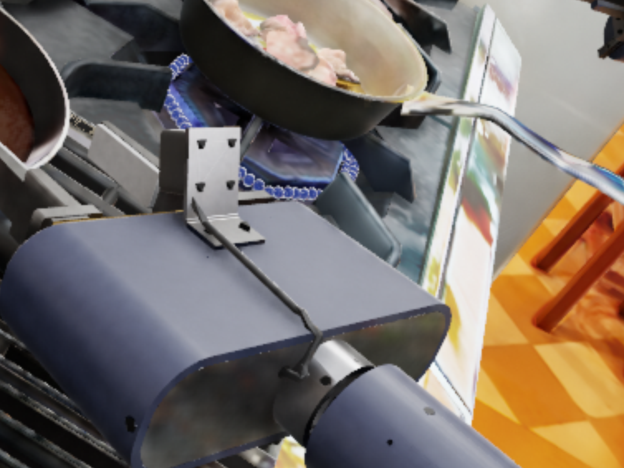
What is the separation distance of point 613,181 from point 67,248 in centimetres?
49.0

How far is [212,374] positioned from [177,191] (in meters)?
0.09

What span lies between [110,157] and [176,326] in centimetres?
17.5

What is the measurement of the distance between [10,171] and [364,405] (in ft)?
0.57

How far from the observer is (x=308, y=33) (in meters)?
0.89

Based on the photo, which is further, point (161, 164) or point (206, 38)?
point (206, 38)

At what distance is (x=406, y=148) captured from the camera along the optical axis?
0.91 meters

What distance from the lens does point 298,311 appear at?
36.7cm

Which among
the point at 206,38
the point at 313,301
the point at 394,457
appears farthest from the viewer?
the point at 206,38

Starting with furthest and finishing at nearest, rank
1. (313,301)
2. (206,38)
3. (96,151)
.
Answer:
(206,38)
(96,151)
(313,301)

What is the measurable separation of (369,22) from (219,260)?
522 mm

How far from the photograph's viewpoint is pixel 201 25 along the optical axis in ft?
2.44

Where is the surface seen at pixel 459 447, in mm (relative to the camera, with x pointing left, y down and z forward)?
(-45, 65, 341)

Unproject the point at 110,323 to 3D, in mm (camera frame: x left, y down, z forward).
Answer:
(63, 28, 337)

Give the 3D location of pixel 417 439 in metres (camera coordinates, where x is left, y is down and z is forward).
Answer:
(-0.032, 0.063, 0.342)

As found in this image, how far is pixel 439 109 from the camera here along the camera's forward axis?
77.6 cm

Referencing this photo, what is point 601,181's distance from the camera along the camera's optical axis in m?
0.75

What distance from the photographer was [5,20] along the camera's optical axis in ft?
2.06

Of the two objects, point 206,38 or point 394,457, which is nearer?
point 394,457

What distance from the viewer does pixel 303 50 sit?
80.1cm

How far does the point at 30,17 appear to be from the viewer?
2.511ft

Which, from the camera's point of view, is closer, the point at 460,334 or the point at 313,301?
the point at 313,301

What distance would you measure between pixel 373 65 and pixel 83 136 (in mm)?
271
